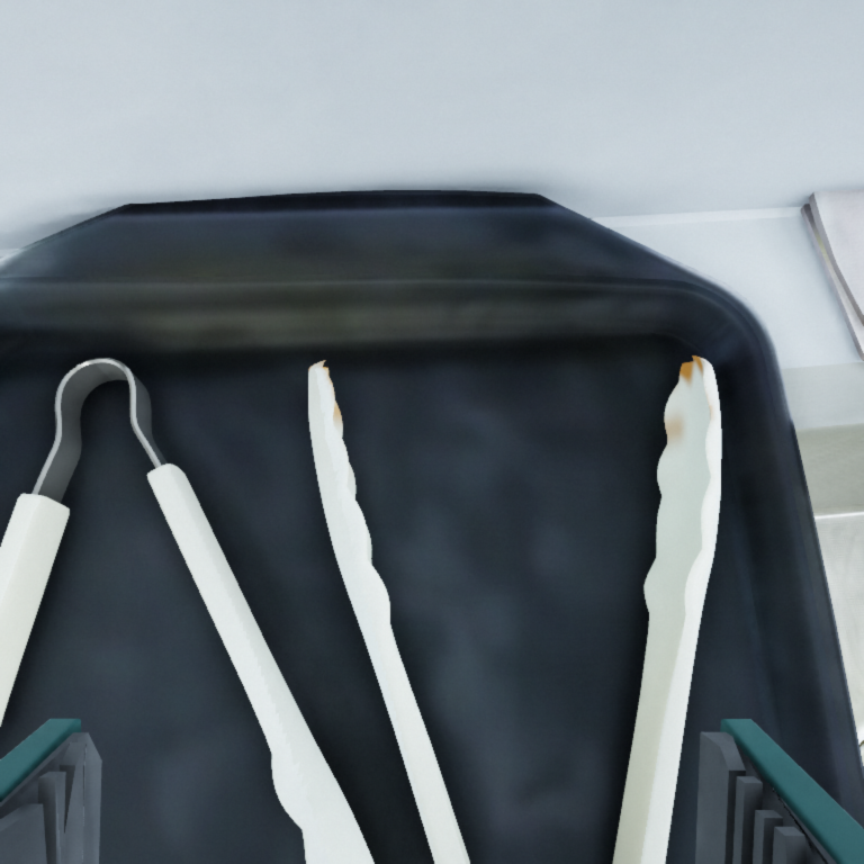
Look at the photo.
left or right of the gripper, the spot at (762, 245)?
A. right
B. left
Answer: A. right
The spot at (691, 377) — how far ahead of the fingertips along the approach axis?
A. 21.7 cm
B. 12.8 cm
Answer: B. 12.8 cm
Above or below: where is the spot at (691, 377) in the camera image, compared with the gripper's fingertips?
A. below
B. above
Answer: B. above
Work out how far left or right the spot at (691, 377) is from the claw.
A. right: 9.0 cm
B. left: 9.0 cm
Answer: A. right: 9.0 cm
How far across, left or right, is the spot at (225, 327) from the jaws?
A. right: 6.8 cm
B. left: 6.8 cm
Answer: B. left: 6.8 cm
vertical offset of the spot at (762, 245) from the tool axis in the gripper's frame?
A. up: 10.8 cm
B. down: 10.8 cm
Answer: A. up: 10.8 cm
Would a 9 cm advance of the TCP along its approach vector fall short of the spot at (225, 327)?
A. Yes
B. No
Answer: A. Yes
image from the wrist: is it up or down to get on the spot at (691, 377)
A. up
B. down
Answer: A. up
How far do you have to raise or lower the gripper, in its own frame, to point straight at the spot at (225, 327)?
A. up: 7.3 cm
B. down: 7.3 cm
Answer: A. up: 7.3 cm
